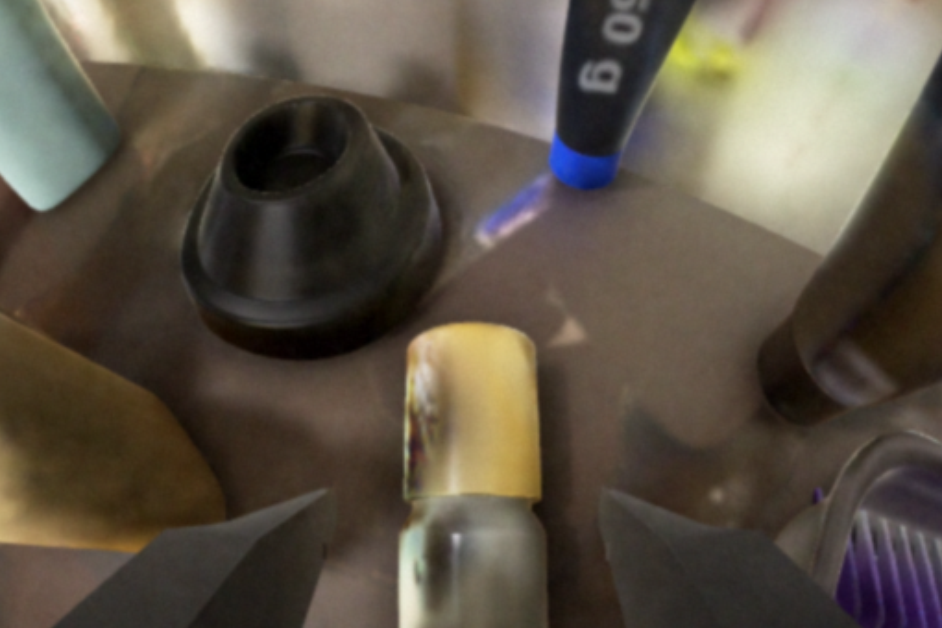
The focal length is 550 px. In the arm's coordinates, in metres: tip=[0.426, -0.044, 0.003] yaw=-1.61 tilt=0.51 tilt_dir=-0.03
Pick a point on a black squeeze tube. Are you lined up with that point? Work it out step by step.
Black squeeze tube: pixel (647, 2)
Spot straight below the gripper: (466, 507)
Gap right in the image ≈ 0.043 m
Gap up in the image ≈ 0.106 m
Image right, in the arm's axes = (cos(yaw), sin(yaw)) = (cos(-1.61), sin(-1.61)) = (-0.039, -0.999)
Image up, in the arm's axes = (-sin(yaw), cos(yaw)) = (0.999, -0.039)
Move = gap right * image right + gap up * image up = 0.043 * (-0.039, -0.999) + 0.106 * (0.999, -0.039) = (0.104, -0.047) m
Target = tip + move = (0.426, -0.044) + (0.104, -0.047) = (0.530, -0.091) m
Distance to move = sqrt(0.104^2 + (-0.047)^2) = 0.114 m
Lined up (within 0.02 m)? 0.114 >= 0.02, so no
